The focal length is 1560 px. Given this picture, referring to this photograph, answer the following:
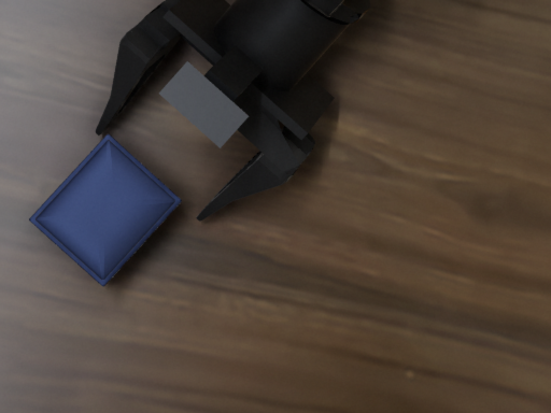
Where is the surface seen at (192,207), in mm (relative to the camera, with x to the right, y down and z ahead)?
(-50, 0, 940)

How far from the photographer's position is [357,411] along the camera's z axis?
94.6 centimetres

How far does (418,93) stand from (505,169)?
0.072 metres

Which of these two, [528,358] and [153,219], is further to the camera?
[528,358]

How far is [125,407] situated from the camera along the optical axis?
0.934m

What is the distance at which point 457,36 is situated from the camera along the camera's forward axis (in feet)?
3.139

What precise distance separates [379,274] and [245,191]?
111 millimetres

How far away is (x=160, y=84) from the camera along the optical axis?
3.082ft

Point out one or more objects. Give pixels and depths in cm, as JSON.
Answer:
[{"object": "dark blue ring box", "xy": [88, 218], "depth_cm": 87.9}]

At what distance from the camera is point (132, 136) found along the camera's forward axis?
3.075 ft

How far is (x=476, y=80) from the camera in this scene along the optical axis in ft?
3.140

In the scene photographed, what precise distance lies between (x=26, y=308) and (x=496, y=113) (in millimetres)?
310

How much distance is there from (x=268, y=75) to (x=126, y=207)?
0.110 m

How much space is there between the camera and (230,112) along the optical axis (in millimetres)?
794

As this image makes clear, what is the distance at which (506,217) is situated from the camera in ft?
3.140

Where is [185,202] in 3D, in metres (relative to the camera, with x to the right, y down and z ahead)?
(-0.054, -0.002, 0.939)
